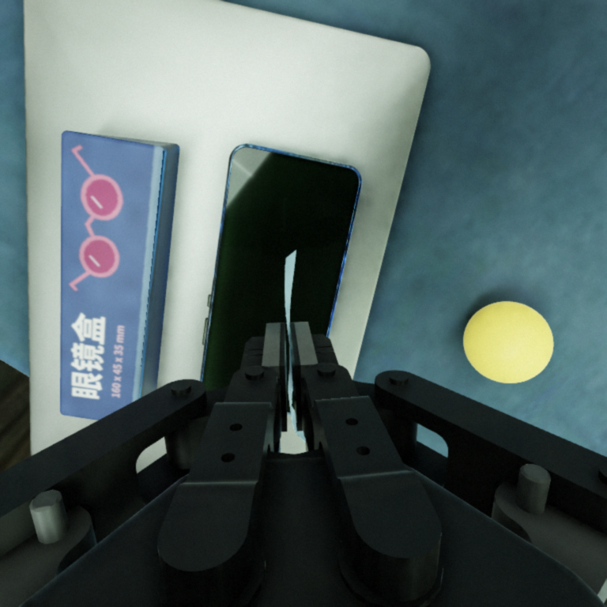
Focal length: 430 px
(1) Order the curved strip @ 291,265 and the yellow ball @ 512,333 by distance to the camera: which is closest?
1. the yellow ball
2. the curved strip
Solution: 2
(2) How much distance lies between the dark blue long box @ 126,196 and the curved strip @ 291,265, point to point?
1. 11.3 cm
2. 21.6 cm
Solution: 1
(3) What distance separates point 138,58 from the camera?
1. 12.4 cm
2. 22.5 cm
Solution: 2
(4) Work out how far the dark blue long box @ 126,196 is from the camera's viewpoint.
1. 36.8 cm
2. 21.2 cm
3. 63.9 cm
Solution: 2
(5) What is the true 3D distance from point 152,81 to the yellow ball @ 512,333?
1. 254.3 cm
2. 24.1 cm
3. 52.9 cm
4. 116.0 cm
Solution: 2
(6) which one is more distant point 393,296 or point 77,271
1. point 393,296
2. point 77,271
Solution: 1
